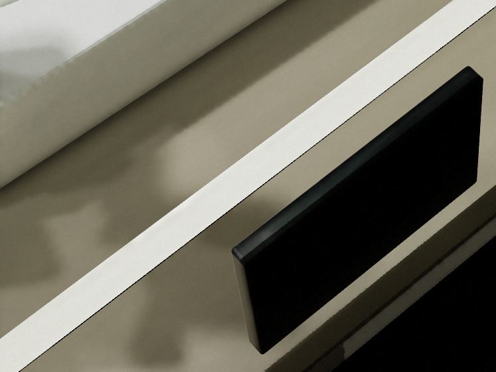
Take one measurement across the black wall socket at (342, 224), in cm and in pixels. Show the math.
Actual size ≈ 12.5 cm
Edge pixels: (242, 306), (481, 112)
Size in the image = √((481 - 242)² + (306 - 112)²) = 308 px
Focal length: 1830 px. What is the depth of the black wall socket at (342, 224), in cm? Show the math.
Depth = focal length · actual size / size in the image = 1830 · 12.5 / 308 = 74.3 cm
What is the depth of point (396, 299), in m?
0.799
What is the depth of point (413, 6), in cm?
87.6
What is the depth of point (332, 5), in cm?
87.6
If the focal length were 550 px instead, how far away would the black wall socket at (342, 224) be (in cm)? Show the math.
Depth = focal length · actual size / size in the image = 550 · 12.5 / 308 = 22.3 cm
